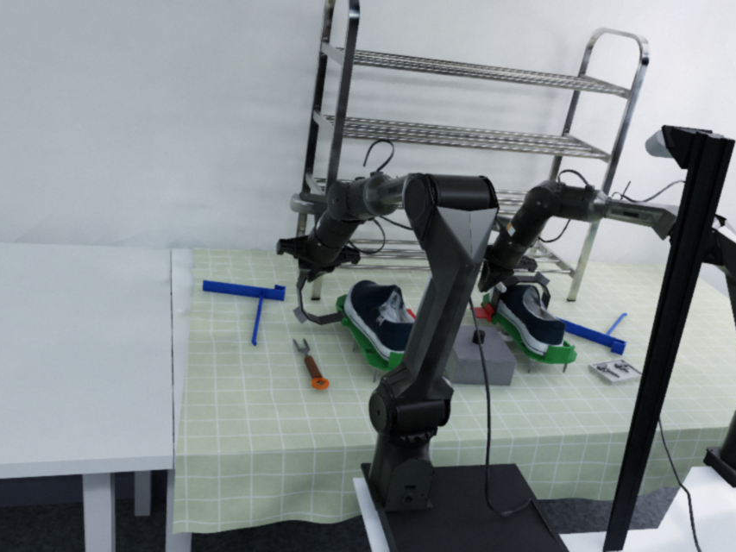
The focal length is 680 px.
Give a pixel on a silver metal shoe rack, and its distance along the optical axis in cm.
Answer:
[558,81], 148.1 cm

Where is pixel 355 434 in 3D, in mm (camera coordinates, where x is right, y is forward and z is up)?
(-20, 1060, -247)

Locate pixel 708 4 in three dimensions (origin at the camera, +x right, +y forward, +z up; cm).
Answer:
(83.6, 166.9, 66.6)

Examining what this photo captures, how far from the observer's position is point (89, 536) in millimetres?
1048

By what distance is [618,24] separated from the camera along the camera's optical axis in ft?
5.365

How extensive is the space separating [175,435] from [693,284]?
73.3 centimetres

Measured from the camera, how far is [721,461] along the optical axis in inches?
43.68

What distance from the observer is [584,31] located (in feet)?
5.323

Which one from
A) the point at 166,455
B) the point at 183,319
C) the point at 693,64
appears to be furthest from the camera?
the point at 693,64

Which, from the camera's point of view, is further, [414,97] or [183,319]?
[414,97]

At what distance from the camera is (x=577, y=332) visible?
147.9cm

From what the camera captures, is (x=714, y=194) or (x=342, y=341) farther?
(x=342, y=341)

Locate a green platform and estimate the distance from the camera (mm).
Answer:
(566, 352), 1266 mm

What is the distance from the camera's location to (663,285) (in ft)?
2.700

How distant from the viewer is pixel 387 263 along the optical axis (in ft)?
5.575

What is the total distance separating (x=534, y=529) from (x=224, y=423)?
473 mm

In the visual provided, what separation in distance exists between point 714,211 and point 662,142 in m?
0.101

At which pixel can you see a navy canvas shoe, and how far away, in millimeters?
[539, 335], 1271 millimeters

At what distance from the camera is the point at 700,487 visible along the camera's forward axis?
1077 millimetres

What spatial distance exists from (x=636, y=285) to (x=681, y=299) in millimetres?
1040
